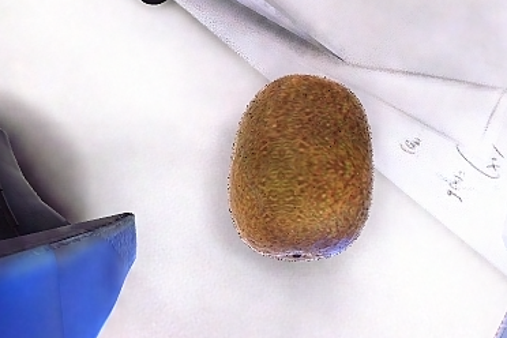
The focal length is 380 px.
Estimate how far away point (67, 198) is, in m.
0.167
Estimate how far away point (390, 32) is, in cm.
19.5
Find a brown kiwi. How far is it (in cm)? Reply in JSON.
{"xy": [301, 145], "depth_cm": 11.9}
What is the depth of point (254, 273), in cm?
15.8
